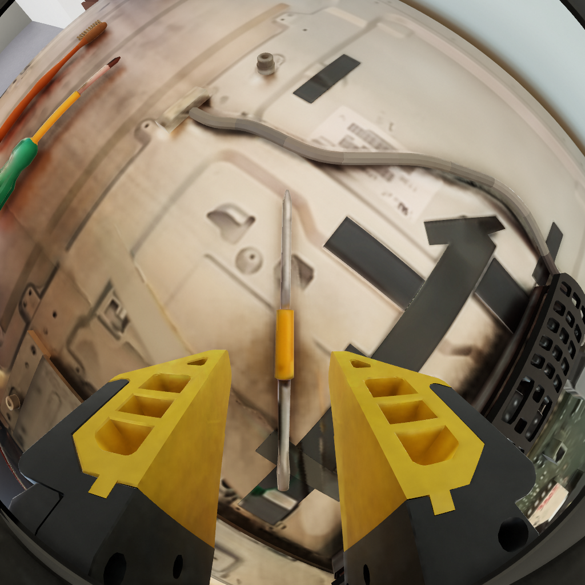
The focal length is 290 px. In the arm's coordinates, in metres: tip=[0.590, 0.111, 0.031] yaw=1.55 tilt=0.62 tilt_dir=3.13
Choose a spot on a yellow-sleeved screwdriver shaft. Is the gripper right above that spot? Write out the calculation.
Yellow-sleeved screwdriver shaft: pixel (284, 340)
Spot straight below the gripper: (281, 344)
Error right in the picture ~ 0.001 m
Error up in the picture ~ 0.002 m
Picture right, in the arm's axes = (cos(yaw), sin(yaw)) = (cos(1.55), sin(1.55)) = (0.021, 1.000)
Picture up, in the arm's axes = (-sin(yaw), cos(yaw)) = (-1.000, 0.021)
Move = error right * picture right + error up * picture up = 0.001 * (0.021, 1.000) + 0.002 * (-1.000, 0.021) = (-0.002, 0.001) m
Target = tip + move = (0.590, 0.111) + (-0.002, 0.001) = (0.588, 0.112) m
Distance to move = sqrt((-0.002)**2 + 0.001**2) = 0.002 m
Lined up (within 0.02 m)? 0.002 < 0.02, so yes
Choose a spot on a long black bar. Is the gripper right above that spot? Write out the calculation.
Long black bar: pixel (533, 307)
Spot straight below the gripper: (281, 344)
Error right in the picture ~ 0.168 m
Error up in the picture ~ 0.016 m
Picture right, in the arm's axes = (cos(yaw), sin(yaw)) = (cos(1.55), sin(1.55)) = (0.021, 1.000)
Picture up, in the arm's axes = (-sin(yaw), cos(yaw)) = (-1.000, 0.021)
Move = error right * picture right + error up * picture up = 0.168 * (0.021, 1.000) + 0.016 * (-1.000, 0.021) = (-0.012, 0.168) m
Target = tip + move = (0.590, 0.111) + (-0.012, 0.168) = (0.578, 0.279) m
Distance to move = sqrt((-0.012)**2 + 0.168**2) = 0.168 m
Lined up (within 0.02 m)? 0.168 >= 0.02, so no
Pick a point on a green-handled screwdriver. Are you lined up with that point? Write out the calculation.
Green-handled screwdriver: pixel (21, 151)
Spot straight below the gripper: (281, 344)
Error right in the picture ~ -0.214 m
Error up in the picture ~ 0.139 m
Picture right, in the arm's axes = (cos(yaw), sin(yaw)) = (cos(1.55), sin(1.55)) = (0.021, 1.000)
Picture up, in the arm's axes = (-sin(yaw), cos(yaw)) = (-1.000, 0.021)
Move = error right * picture right + error up * picture up = -0.214 * (0.021, 1.000) + 0.139 * (-1.000, 0.021) = (-0.143, -0.211) m
Target = tip + move = (0.590, 0.111) + (-0.143, -0.211) = (0.447, -0.100) m
Distance to move = sqrt((-0.143)**2 + (-0.211)**2) = 0.255 m
Lined up (within 0.02 m)? 0.255 >= 0.02, so no
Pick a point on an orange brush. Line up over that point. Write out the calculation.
Orange brush: pixel (13, 116)
Spot straight below the gripper: (281, 344)
Error right in the picture ~ -0.277 m
Error up in the picture ~ 0.204 m
Picture right, in the arm's axes = (cos(yaw), sin(yaw)) = (cos(1.55), sin(1.55)) = (0.021, 1.000)
Picture up, in the arm's axes = (-sin(yaw), cos(yaw)) = (-1.000, 0.021)
Move = error right * picture right + error up * picture up = -0.277 * (0.021, 1.000) + 0.204 * (-1.000, 0.021) = (-0.210, -0.273) m
Target = tip + move = (0.590, 0.111) + (-0.210, -0.273) = (0.380, -0.162) m
Distance to move = sqrt((-0.210)**2 + (-0.273)**2) = 0.344 m
Lined up already (within 0.02 m)? 0.344 >= 0.02, so no
